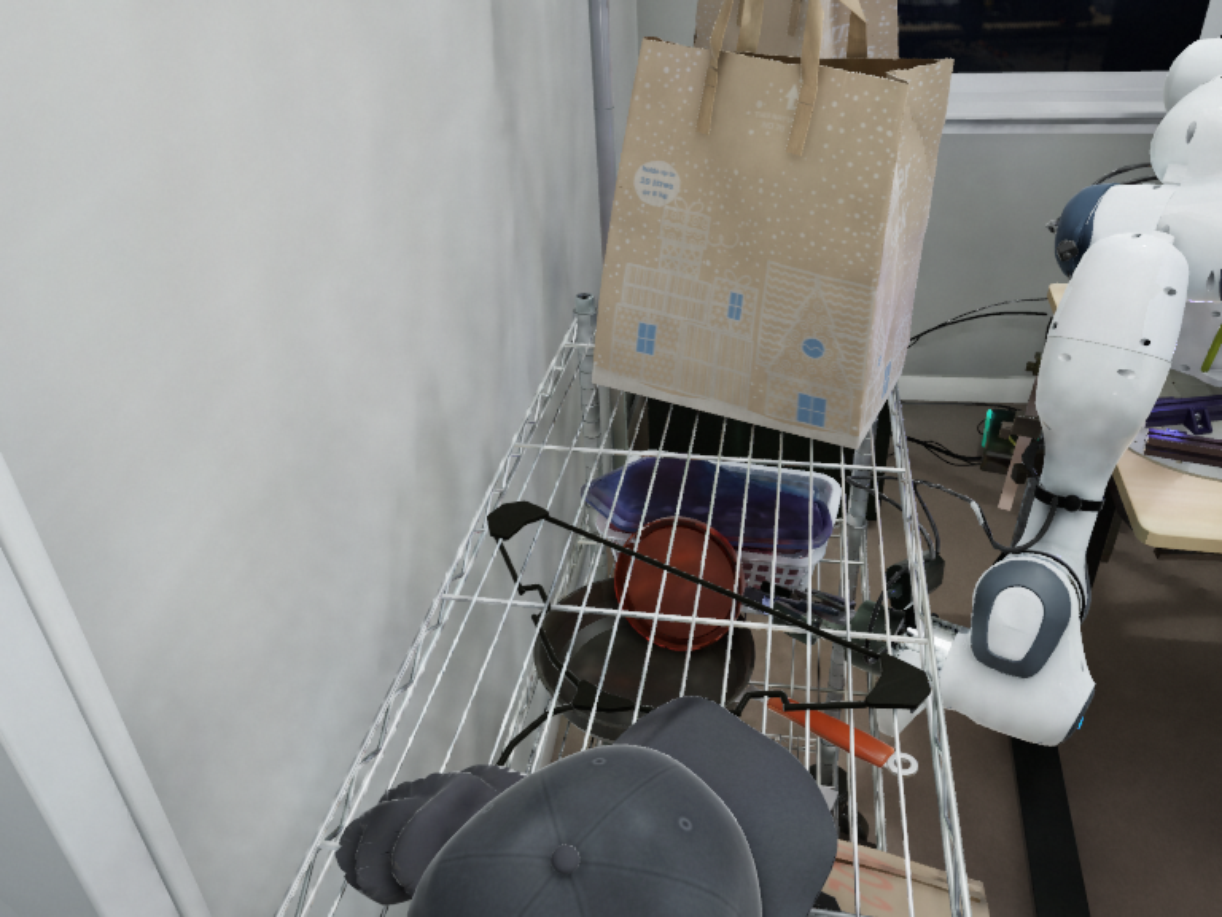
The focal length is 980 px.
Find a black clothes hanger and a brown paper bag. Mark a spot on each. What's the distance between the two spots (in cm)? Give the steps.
Black clothes hanger: at (506, 519), depth ~ 88.9 cm
Brown paper bag: at (737, 241), depth ~ 95.2 cm
Offset in the image plane ~ 34.4 cm
Depth offset = 95.2 - 88.9 = 6.3 cm
Straight-line distance = sqrt(offset in the image plane**2 + depth offset**2) = sqrt(34.4**2 + 6.3**2) = 35.0 cm
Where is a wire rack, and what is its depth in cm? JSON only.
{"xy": [853, 551], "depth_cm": 138.1}
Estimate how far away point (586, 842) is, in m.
0.466
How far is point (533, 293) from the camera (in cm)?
165.2
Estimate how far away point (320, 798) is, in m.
0.860
